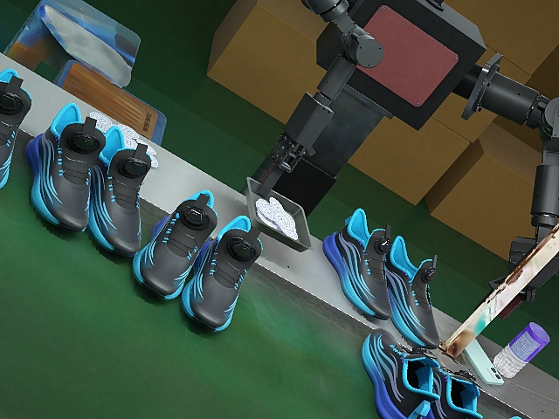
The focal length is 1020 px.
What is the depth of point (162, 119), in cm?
278.3
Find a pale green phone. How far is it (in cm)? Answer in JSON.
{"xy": [475, 352], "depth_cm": 238.3}
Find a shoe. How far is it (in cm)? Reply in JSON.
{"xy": [406, 394], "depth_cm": 192.5}
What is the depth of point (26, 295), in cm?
160.1
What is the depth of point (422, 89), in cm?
249.4
